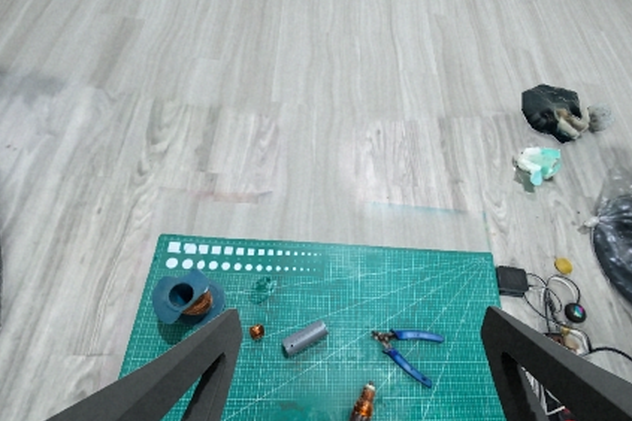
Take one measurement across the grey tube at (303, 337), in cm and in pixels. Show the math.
Actual size: about 6.5 cm
Endpoints: (285, 348), (325, 326)
Apparent size = sqrt((325 - 285)^2 + (348 - 326)^2) = 46 px
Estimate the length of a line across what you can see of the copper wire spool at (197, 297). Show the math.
Actual size: about 10.0 cm
Endpoints: (154, 308), (223, 291)
Apparent size = sqrt((223 - 154)^2 + (308 - 291)^2) = 71 px
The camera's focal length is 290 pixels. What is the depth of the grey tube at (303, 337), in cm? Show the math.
Depth = focal length * actual size / apparent size = 290 * 6.5 / 46 = 41.0 cm
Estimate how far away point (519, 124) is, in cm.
109.2
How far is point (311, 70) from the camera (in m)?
1.050
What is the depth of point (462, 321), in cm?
51.3
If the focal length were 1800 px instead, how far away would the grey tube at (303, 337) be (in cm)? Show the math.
Depth = focal length * actual size / apparent size = 1800 * 6.5 / 46 = 254.3 cm
